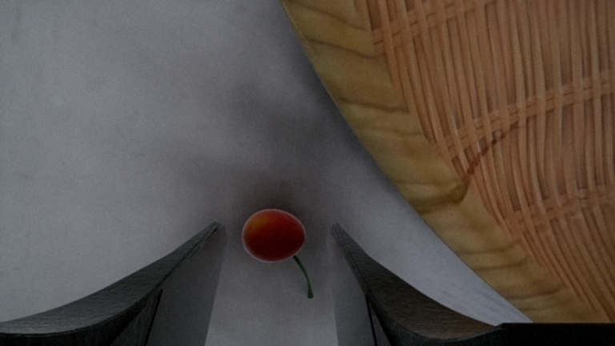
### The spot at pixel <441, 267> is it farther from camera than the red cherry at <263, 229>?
yes

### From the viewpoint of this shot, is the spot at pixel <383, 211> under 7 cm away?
no

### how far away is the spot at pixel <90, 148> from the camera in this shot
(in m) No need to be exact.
Depth: 0.15 m.

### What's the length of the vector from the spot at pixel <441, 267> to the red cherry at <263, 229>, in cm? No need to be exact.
About 9 cm.

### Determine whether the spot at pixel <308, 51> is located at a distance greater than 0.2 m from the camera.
no

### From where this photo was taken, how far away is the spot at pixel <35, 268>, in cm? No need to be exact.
Estimated at 17 cm.

